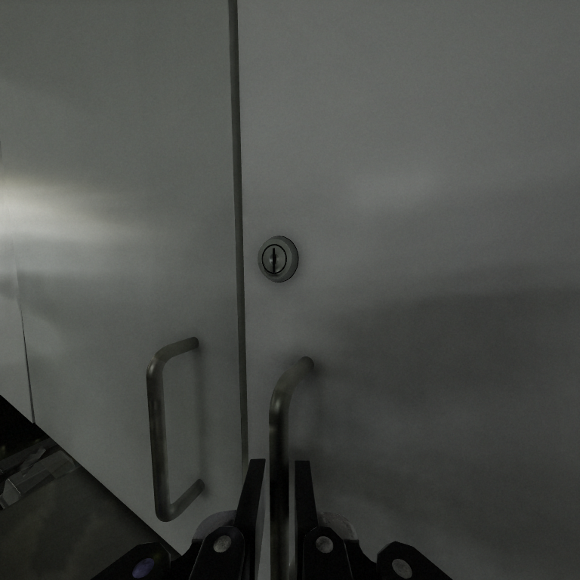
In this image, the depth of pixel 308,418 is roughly 0.115 metres.
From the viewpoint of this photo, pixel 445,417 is 0.086 metres away.
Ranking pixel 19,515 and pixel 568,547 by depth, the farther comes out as pixel 19,515.
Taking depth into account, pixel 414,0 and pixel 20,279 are 0.475 metres apart.
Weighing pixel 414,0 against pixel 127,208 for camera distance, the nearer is pixel 414,0.
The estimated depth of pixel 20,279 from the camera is 0.307 metres.
